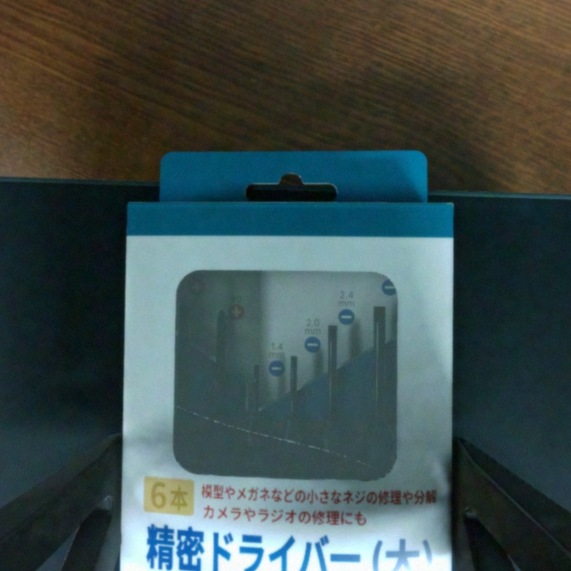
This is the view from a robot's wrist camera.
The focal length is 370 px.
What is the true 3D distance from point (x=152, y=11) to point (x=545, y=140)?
Approx. 20.8 cm
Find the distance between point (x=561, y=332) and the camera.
Approx. 10.0 cm
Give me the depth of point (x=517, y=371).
Approx. 10.0 cm
